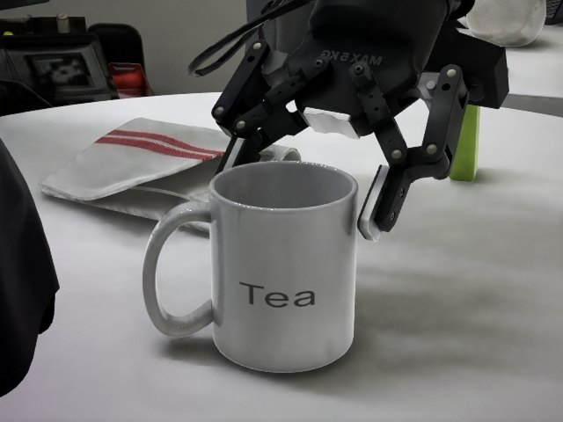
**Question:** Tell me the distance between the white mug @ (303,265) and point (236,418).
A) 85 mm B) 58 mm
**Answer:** A

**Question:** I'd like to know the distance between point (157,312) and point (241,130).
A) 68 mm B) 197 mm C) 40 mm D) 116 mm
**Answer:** D

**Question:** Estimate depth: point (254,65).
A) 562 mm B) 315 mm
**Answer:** A

